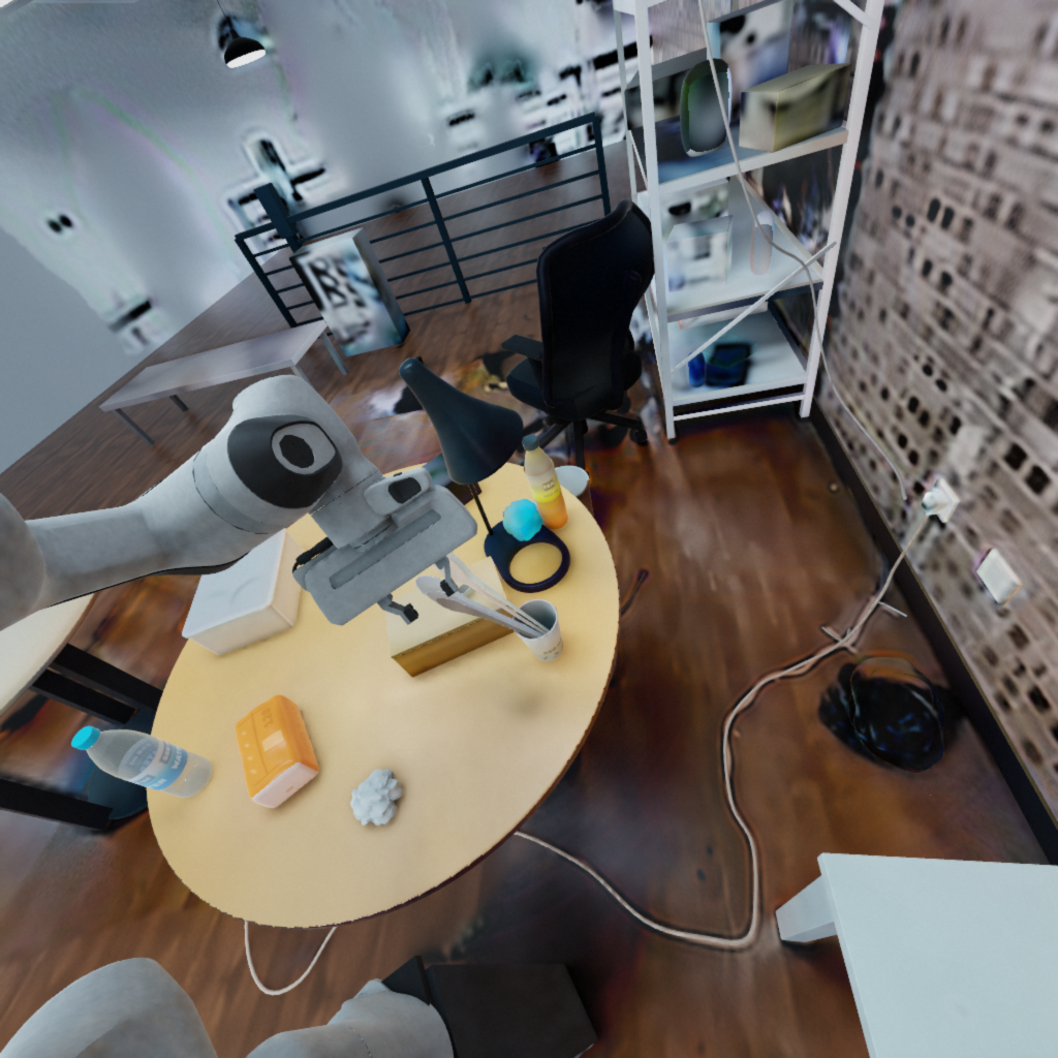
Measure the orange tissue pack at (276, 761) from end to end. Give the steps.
Actual size ~ 17.0 cm
Edge pixels: (259, 704), (288, 797)
Apparent size = sqrt((288 - 259)**2 + (797 - 704)**2) = 97 px
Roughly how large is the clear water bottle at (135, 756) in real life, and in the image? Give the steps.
Actual size ~ 20.1 cm
Edge pixels: (95, 743), (208, 781)
Apparent size = sqrt((208 - 95)**2 + (781 - 743)**2) = 119 px
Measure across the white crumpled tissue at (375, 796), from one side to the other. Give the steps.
Actual size ~ 6.9 cm
Edge pixels: (362, 783), (393, 815)
Apparent size = sqrt((393 - 362)**2 + (815 - 783)**2) = 45 px
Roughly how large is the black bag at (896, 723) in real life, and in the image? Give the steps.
Actual size ~ 29.3 cm
Edge pixels: (896, 657), (896, 766)
Apparent size = 766 - 657 = 109 px
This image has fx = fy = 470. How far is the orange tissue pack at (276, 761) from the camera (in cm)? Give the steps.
Depth = focal length * actual size / apparent size = 470 * 17.0 / 97 = 82.4 cm
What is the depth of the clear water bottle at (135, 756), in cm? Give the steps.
Depth = focal length * actual size / apparent size = 470 * 20.1 / 119 = 79.4 cm
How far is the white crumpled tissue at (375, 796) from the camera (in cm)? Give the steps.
Depth = focal length * actual size / apparent size = 470 * 6.9 / 45 = 72.1 cm
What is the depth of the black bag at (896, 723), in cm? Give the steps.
Depth = focal length * actual size / apparent size = 470 * 29.3 / 109 = 126.3 cm
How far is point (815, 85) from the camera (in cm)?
135.4
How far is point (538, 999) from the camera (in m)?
0.837
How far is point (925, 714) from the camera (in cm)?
118.1
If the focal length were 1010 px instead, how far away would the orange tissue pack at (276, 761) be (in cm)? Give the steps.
Depth = focal length * actual size / apparent size = 1010 * 17.0 / 97 = 177.0 cm
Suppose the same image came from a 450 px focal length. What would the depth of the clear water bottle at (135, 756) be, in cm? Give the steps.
Depth = focal length * actual size / apparent size = 450 * 20.1 / 119 = 76.0 cm
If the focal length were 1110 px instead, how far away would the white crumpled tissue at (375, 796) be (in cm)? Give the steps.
Depth = focal length * actual size / apparent size = 1110 * 6.9 / 45 = 170.2 cm
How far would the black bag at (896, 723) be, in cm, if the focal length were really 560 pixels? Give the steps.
Depth = focal length * actual size / apparent size = 560 * 29.3 / 109 = 150.5 cm
